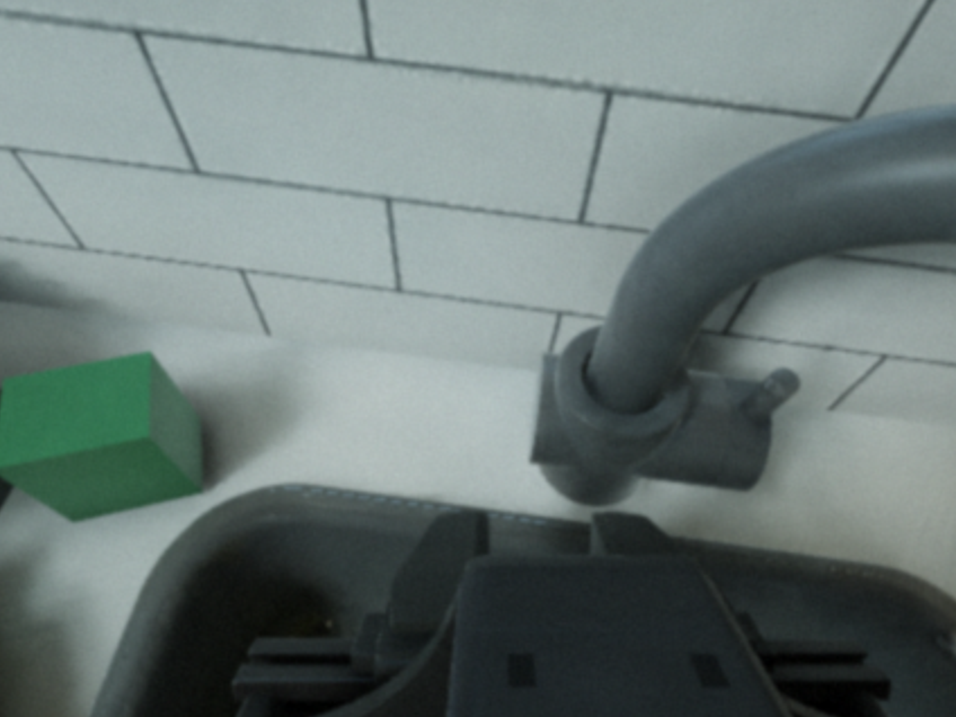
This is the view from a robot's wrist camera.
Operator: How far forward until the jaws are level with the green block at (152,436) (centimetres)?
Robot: 2.5 centimetres.
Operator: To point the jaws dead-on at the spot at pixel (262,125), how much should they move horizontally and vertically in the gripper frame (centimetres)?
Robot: 6.3 centimetres left; 9.4 centimetres up.
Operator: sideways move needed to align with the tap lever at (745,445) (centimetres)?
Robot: 5.6 centimetres right.
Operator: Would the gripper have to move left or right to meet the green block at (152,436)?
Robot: Left.
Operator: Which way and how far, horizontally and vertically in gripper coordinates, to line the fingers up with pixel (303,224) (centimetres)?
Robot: 6.2 centimetres left; 7.1 centimetres up.
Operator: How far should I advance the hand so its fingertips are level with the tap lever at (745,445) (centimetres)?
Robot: 2.8 centimetres.
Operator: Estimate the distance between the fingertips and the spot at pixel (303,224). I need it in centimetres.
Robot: 10.6 centimetres.
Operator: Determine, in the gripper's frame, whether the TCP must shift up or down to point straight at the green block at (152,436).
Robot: Up.
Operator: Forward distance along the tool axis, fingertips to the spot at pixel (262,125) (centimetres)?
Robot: 2.8 centimetres.
